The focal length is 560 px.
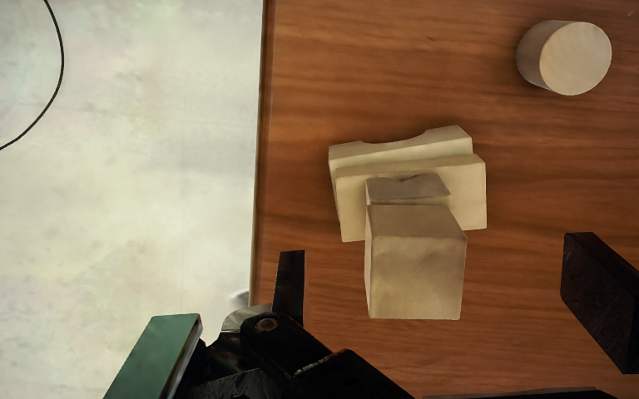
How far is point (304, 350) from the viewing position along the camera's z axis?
0.108 metres

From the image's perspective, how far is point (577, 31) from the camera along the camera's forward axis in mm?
221

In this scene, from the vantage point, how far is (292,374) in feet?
0.333

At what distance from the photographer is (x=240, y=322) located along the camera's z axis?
0.130 meters

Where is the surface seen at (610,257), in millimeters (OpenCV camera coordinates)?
(73, 15, 142)

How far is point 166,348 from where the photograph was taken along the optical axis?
0.106m

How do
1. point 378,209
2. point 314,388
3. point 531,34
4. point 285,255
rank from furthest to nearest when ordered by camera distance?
point 531,34 > point 378,209 > point 285,255 > point 314,388

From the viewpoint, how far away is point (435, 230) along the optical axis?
0.577ft

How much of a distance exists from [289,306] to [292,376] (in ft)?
0.104

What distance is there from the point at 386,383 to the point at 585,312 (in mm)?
83

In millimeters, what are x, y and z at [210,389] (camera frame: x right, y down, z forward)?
(-21, 38, 111)

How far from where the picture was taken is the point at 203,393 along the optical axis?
0.364ft

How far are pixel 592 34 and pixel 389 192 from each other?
0.103 meters

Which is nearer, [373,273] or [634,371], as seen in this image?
[634,371]

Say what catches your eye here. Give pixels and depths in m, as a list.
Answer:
- wooden cylinder block [557, 63]: 0.225 m
- notched wooden block [412, 190]: 0.206 m
- wooden arch block [452, 142]: 0.237 m

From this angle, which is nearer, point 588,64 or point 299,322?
point 299,322

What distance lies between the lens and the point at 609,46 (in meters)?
0.222

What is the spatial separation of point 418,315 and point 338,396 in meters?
0.095
